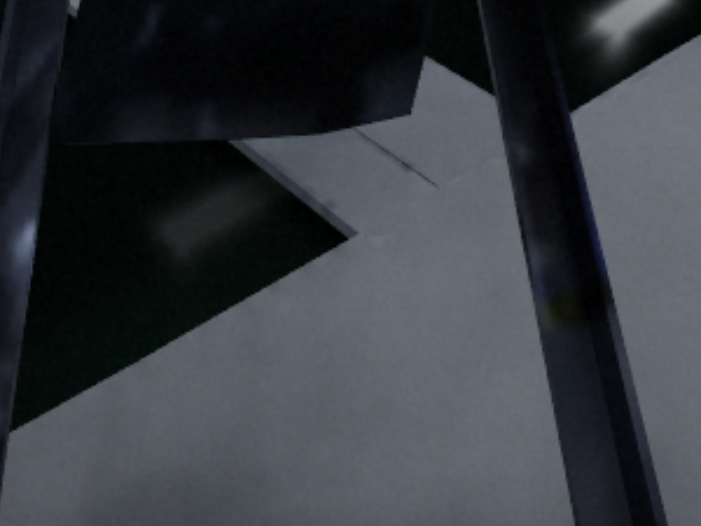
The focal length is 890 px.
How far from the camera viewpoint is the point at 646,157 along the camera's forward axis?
0.758 feet

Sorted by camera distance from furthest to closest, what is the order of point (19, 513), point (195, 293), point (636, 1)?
point (636, 1) > point (195, 293) > point (19, 513)

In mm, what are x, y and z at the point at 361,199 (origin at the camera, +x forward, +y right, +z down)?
(211, 2, -15)

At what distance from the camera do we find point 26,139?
0.382 feet

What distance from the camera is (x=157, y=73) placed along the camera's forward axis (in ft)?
0.414

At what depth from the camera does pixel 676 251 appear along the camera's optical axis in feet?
0.686

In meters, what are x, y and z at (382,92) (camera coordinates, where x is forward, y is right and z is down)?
(0.129, 0.004, -0.024)

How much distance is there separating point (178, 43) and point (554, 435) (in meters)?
0.101

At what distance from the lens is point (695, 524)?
16.4 centimetres

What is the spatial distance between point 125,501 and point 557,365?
0.085 m

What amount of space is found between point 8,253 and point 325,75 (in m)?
0.051

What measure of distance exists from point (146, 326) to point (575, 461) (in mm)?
113

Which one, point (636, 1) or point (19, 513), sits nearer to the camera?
point (19, 513)

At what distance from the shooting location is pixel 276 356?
0.589 ft

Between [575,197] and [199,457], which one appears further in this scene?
[199,457]

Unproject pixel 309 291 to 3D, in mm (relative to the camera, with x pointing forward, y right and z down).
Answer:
(191, -9, 6)

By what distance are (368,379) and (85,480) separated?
0.187ft

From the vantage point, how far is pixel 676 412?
0.588 ft

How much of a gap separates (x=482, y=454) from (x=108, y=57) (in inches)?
3.85

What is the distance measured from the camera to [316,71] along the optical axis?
0.129 metres

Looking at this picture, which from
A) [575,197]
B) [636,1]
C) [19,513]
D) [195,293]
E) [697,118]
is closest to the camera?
[575,197]

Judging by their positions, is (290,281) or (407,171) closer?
(290,281)

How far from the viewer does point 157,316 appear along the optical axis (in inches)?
7.63
